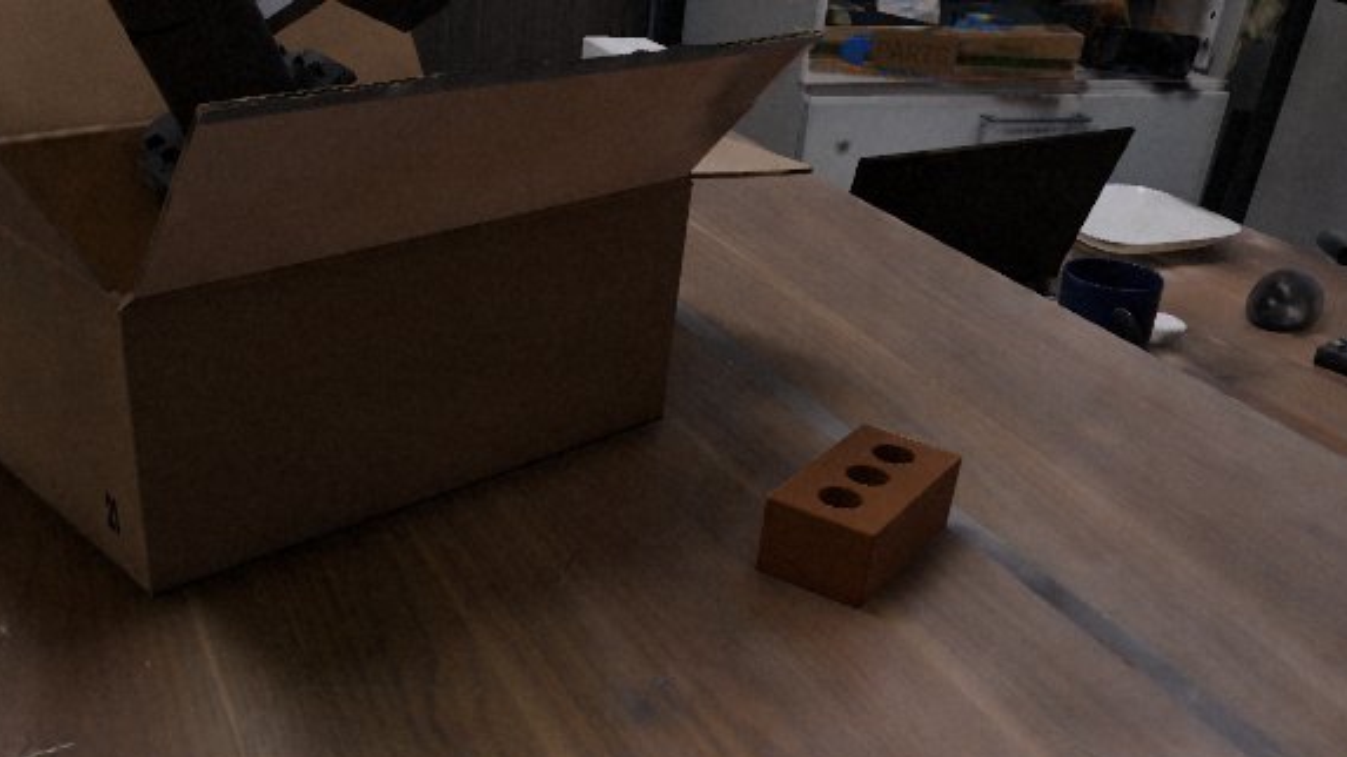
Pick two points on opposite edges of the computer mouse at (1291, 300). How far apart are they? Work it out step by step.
Real size: about 7.4 cm
Opposite edges: (1246, 300), (1322, 300)
Apparent size = 1322 - 1246 = 76 px
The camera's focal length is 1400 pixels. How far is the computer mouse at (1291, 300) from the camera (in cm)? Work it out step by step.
Depth = focal length * real size / apparent size = 1400 * 7.4 / 76 = 136.3 cm
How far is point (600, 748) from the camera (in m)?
0.52
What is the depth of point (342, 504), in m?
0.64
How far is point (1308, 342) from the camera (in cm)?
141.2
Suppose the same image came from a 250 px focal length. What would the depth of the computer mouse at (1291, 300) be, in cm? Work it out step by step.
Depth = focal length * real size / apparent size = 250 * 7.4 / 76 = 24.3 cm
